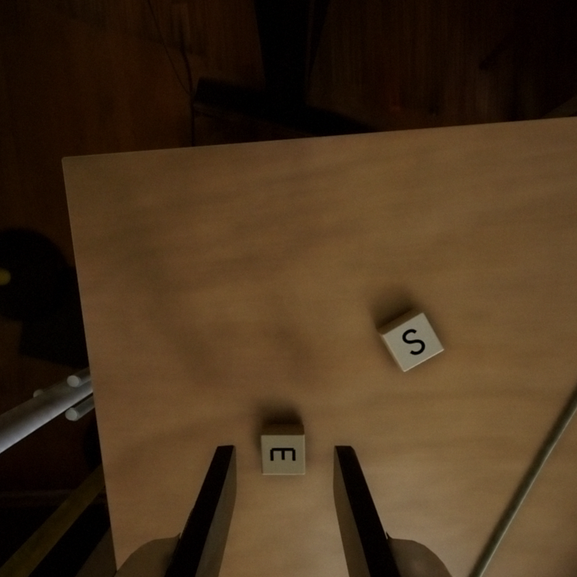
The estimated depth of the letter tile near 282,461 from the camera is 0.095 metres.
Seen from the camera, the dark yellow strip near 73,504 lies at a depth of 0.656 metres.
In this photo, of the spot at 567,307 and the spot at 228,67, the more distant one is the spot at 228,67.
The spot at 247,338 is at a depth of 0.097 metres.
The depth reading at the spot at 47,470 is 0.927 metres.
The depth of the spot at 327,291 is 0.094 metres.
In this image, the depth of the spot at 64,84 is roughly 0.770 metres.
